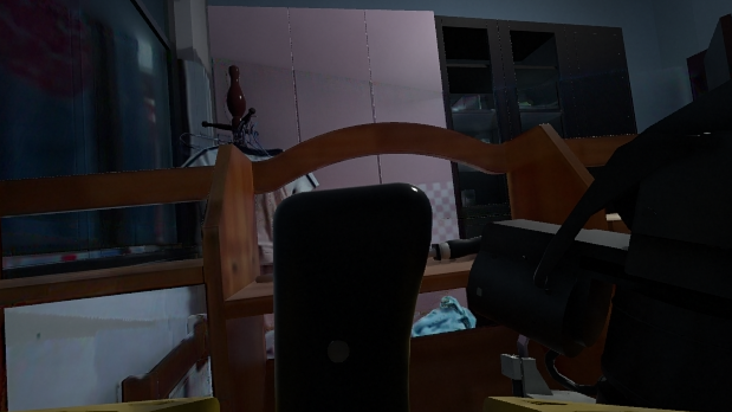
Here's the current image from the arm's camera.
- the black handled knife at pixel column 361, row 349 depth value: 0.053 m.
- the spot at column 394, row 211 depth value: 0.055 m.
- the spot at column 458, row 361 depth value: 0.346 m.
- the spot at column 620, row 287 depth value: 0.140 m.
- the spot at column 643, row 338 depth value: 0.124 m.
